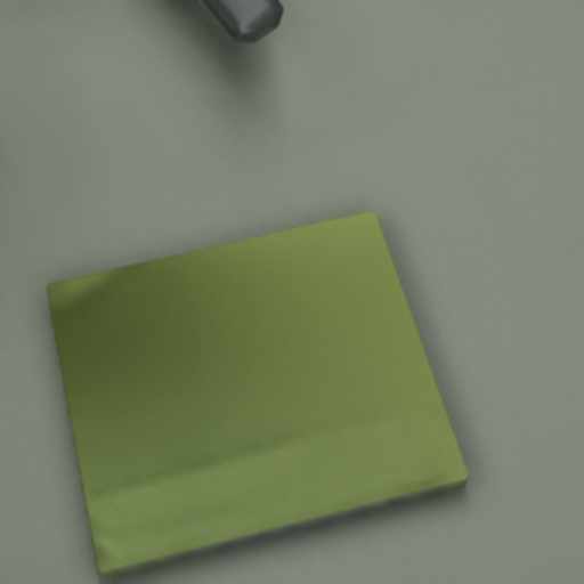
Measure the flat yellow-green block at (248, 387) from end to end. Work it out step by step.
Physical size ≈ 11.8 cm
Edge pixels: (73, 432), (423, 344)
Apparent size = √((423 - 73)² + (432 - 344)²) = 361 px
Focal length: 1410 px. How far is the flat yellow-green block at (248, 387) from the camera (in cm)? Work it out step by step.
Depth = focal length × physical size / apparent size = 1410 × 11.8 / 361 = 46.1 cm
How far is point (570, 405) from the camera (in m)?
0.466
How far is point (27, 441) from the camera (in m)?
0.462
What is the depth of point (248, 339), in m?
0.466
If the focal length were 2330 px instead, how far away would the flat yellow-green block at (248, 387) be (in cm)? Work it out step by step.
Depth = focal length × physical size / apparent size = 2330 × 11.8 / 361 = 76.2 cm
